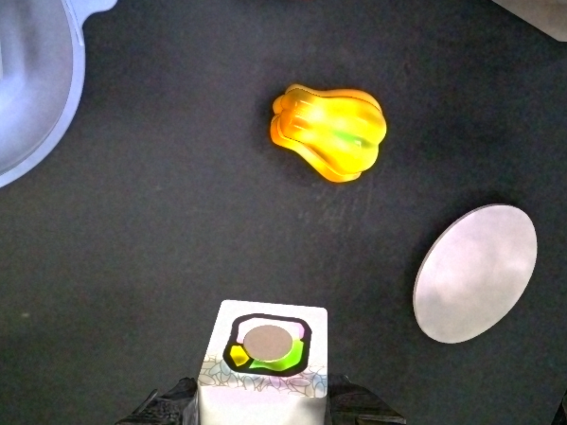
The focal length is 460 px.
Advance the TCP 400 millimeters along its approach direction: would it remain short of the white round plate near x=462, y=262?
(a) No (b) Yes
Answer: (a)
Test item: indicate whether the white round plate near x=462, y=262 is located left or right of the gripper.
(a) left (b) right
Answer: (b)
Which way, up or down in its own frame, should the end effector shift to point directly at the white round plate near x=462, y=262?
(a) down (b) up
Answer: (a)
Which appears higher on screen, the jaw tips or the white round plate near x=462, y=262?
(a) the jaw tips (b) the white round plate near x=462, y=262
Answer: (b)
